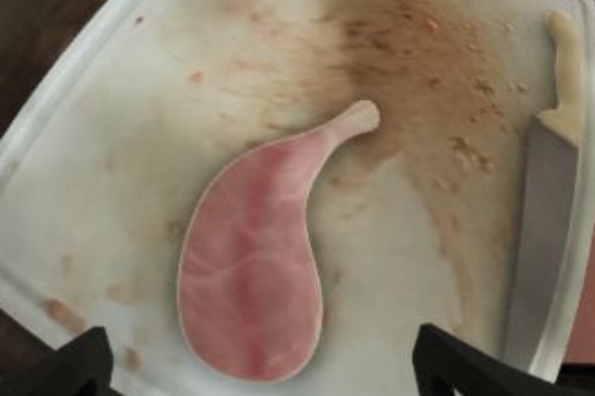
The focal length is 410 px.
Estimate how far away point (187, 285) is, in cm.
19.8
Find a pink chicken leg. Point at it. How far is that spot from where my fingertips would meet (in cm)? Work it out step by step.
Where the fingertips would meet: pixel (264, 348), depth: about 10.7 cm
Pink chicken leg: pixel (223, 269), depth: about 19.6 cm
Forward = object depth - fingertip depth = 19.6 - 10.7 = 8.9 cm
Right of the fingertips: about -2.1 cm
Down from the fingertips: about -0.3 cm
Total distance = sqrt(forward^2 + right^2 + down^2) = sqrt(8.9^2 + (-2.1)^2 + (-0.3)^2) = 9.1 cm
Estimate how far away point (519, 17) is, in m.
0.30
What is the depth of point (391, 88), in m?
0.27
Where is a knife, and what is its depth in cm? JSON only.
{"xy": [555, 126], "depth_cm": 24.9}
